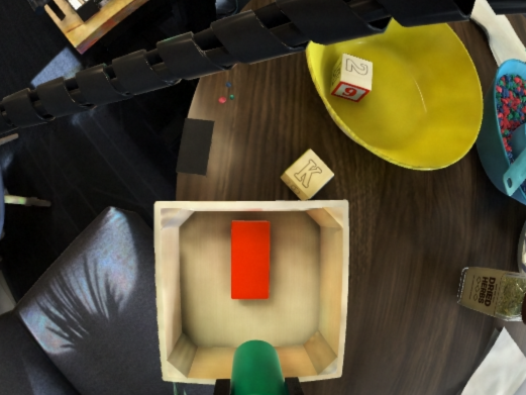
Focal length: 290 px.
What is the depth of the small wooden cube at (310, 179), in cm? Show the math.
True size ~ 2.9 cm
Endpoints: (294, 162), (319, 189)
Size in pixels = sqrt((319 - 294)**2 + (189 - 162)**2) = 37 px
Distance from the camera = focal length * true size / size in pixels = 290 * 2.9 / 37 = 22.7 cm
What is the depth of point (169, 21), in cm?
140.4
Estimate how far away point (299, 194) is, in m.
0.24
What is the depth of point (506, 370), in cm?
21.7
